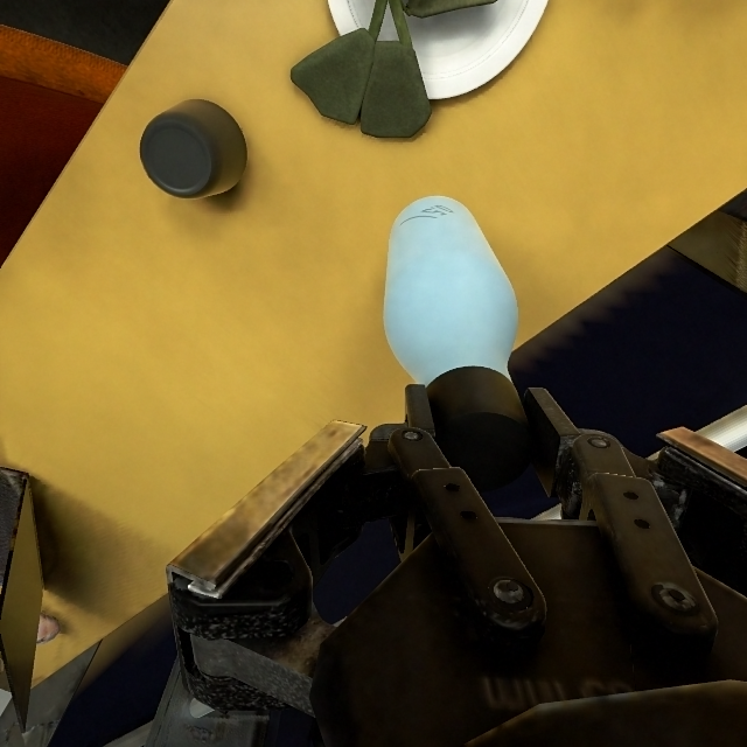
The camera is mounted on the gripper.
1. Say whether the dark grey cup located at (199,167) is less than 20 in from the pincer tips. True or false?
true
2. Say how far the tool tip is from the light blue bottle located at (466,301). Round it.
roughly 2 in
